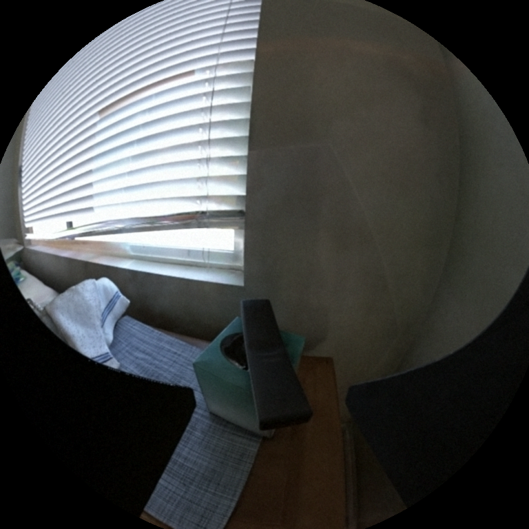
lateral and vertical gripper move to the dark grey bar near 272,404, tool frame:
0.003 m to the right, 0.060 m down
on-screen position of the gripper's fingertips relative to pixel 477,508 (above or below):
above
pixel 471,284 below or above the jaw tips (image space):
above
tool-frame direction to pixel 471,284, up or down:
up
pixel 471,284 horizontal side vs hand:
right
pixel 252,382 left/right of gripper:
left
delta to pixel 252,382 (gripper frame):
0.015 m to the left, 0.056 m down, 0.083 m forward
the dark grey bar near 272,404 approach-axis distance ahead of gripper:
0.056 m
